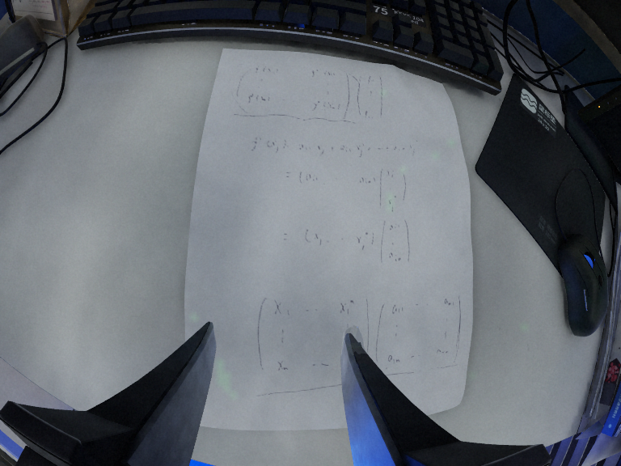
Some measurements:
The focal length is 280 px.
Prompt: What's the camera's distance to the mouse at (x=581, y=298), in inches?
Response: Its depth is about 7.5 in.

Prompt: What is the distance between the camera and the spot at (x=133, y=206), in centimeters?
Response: Roughly 17.2 cm.

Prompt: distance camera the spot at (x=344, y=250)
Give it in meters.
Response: Depth: 0.188 m.

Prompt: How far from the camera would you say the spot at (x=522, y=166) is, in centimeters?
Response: It's 23.1 cm away.

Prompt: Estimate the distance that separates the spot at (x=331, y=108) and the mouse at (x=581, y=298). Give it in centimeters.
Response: I'd say 31.4 cm.

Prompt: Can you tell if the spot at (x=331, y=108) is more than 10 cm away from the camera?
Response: yep

